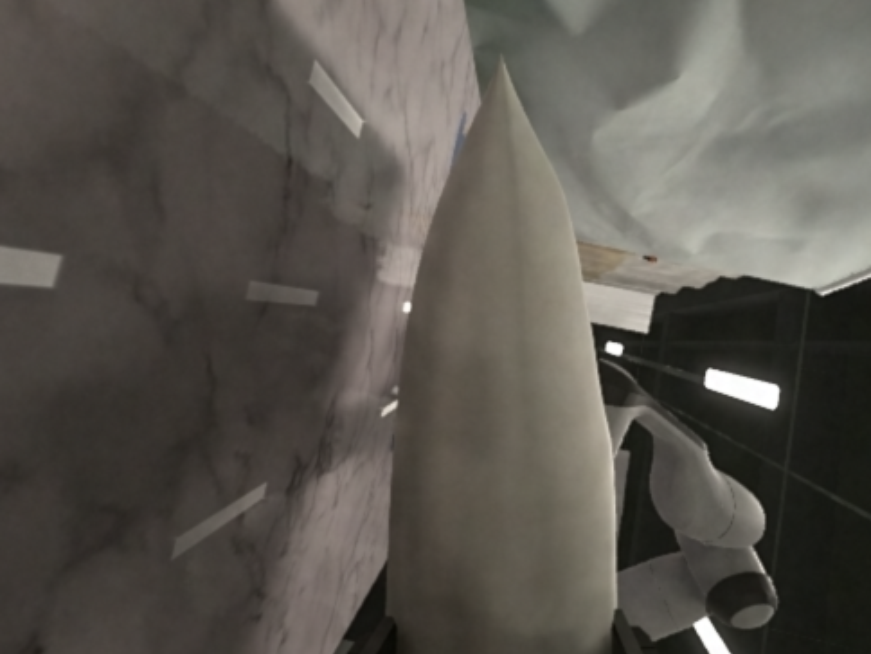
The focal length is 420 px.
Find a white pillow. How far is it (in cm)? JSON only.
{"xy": [502, 496], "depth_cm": 12.4}
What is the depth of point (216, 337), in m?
0.177
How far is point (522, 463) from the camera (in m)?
0.126
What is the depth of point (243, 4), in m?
0.158
